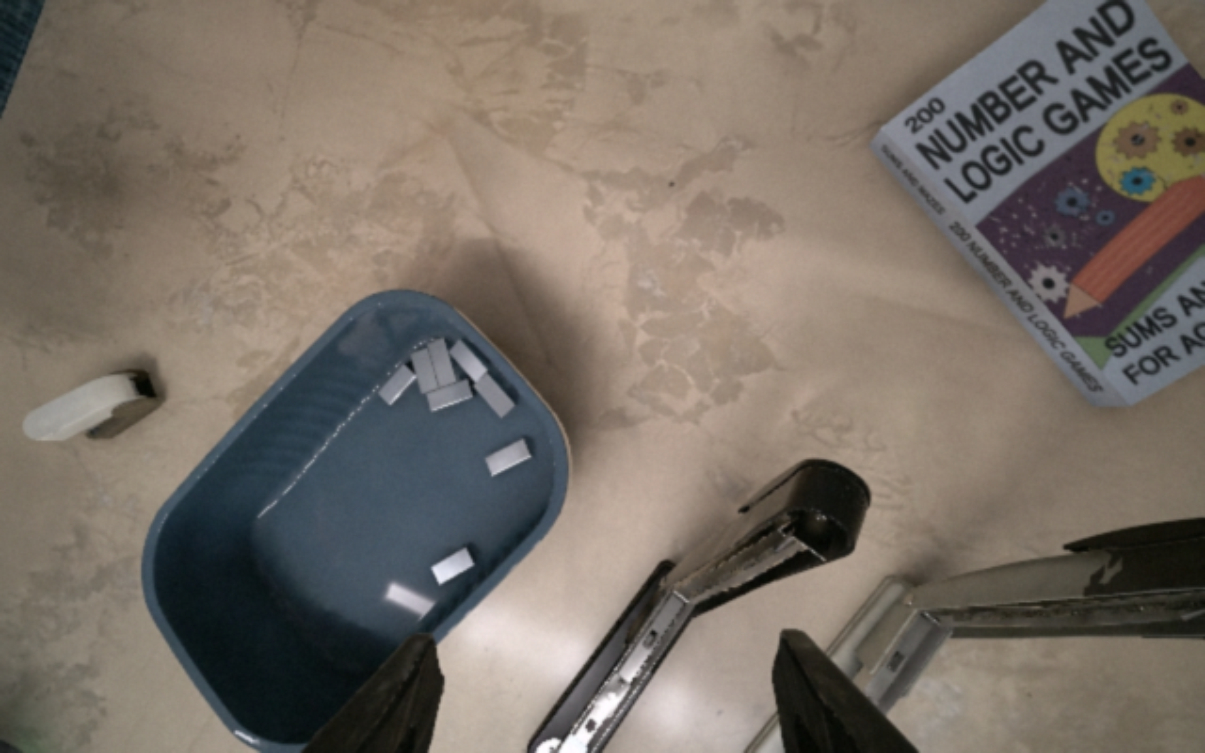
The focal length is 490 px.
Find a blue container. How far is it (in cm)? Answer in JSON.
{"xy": [339, 505], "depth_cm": 33.0}
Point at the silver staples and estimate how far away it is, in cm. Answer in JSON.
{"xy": [445, 377], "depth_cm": 31.9}
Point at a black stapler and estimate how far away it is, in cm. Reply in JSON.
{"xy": [767, 533], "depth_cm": 18.6}
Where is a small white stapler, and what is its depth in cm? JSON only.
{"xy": [104, 401], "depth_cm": 33.2}
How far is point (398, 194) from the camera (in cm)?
34.5
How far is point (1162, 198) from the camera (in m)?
0.245
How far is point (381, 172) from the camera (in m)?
0.348
